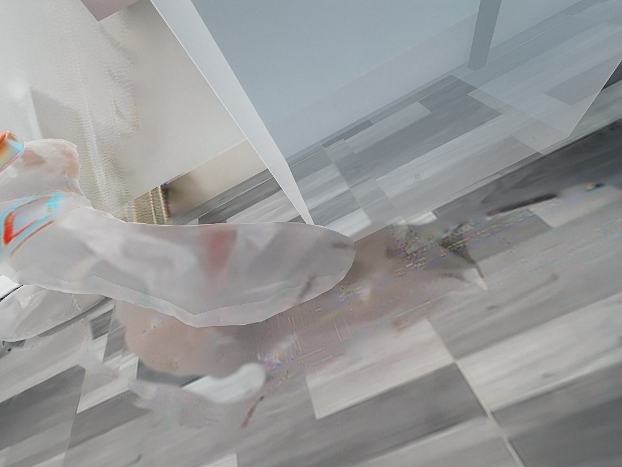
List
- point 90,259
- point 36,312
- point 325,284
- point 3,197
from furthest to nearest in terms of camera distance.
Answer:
point 36,312 > point 3,197 > point 90,259 > point 325,284

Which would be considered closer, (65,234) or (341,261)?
(341,261)

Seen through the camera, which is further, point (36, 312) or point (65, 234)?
point (36, 312)

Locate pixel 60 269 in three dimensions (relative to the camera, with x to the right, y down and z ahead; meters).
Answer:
(-0.159, 0.023, 0.147)

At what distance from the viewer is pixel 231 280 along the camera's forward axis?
12.3cm

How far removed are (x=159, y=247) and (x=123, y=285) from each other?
30 mm

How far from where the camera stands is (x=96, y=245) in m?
0.150

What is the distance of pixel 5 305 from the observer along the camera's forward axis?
0.539 metres

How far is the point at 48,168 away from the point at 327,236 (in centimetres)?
29.3

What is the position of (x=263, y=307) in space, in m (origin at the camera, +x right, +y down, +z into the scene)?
(-0.024, 0.039, 0.120)

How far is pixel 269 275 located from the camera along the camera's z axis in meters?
0.121

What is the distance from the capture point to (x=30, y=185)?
0.206 m

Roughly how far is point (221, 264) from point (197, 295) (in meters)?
0.020

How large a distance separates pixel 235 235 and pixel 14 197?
0.703ft

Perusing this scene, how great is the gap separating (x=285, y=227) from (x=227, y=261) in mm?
38

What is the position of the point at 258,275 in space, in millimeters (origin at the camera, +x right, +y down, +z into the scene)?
(-28, 22, 122)

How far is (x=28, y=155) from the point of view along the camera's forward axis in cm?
24.9

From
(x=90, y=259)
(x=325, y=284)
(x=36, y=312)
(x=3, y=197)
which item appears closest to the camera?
(x=325, y=284)

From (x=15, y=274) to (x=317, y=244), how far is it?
0.209 metres

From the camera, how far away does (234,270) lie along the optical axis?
12.5 cm

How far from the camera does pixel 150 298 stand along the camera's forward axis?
134mm

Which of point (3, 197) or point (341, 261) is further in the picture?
point (3, 197)

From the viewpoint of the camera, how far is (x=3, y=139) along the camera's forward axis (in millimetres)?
137
